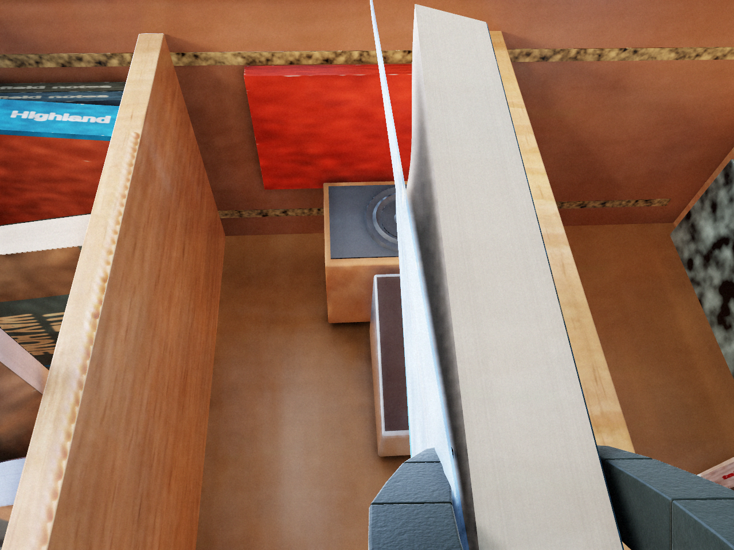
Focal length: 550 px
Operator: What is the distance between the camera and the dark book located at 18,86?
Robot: Close to 53.2 cm.
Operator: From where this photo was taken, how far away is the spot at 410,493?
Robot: Depth: 11.1 cm.
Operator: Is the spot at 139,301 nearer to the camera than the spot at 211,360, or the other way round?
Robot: The spot at 139,301, I think.
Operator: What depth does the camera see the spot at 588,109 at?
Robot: Maybe 60.7 cm.
